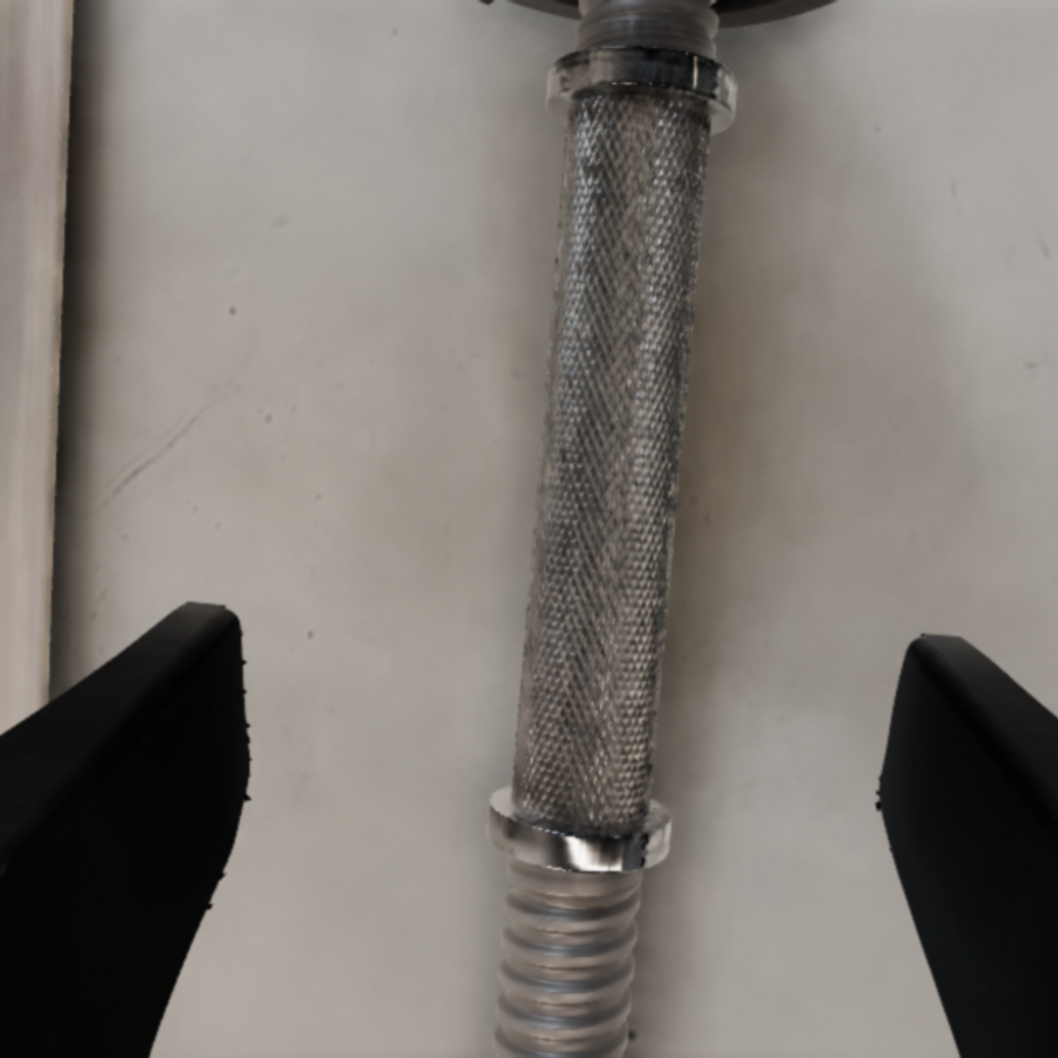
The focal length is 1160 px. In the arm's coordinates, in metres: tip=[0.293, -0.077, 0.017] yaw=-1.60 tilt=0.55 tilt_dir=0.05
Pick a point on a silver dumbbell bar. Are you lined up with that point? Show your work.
Silver dumbbell bar: at (642, 109)
Where the gripper would land: (581, 668)
Gap right in the image ≈ 0.007 m
Gap up in the image ≈ 0.092 m
Image right, in the arm's axes = (cos(yaw), sin(yaw)) = (cos(-1.60), sin(-1.60)) = (-0.029, -1.000)
Image up, in the arm's axes = (-sin(yaw), cos(yaw)) = (1.000, -0.029)
Move = gap right · image right + gap up · image up = 0.007 · (-0.029, -1.000) + 0.092 · (1.000, -0.029) = (0.092, -0.010) m
Target = tip + move = (0.293, -0.077) + (0.092, -0.010) = (0.385, -0.087) m
Distance to move = √(0.092² + (-0.010)²) = 0.093 m
Lined up (within 0.02 m)? 0.093 ≥ 0.02, so no
